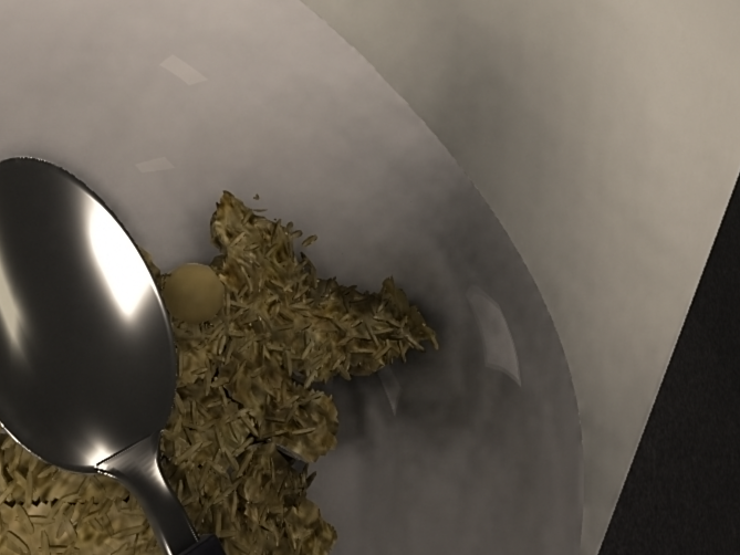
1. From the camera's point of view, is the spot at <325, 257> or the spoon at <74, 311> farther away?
The spot at <325, 257>.
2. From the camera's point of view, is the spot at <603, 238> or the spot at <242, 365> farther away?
The spot at <603, 238>.
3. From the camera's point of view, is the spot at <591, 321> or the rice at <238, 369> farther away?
The spot at <591, 321>.
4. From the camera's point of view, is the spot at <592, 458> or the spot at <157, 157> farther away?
The spot at <592, 458>.
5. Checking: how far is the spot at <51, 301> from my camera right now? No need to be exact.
13 centimeters.
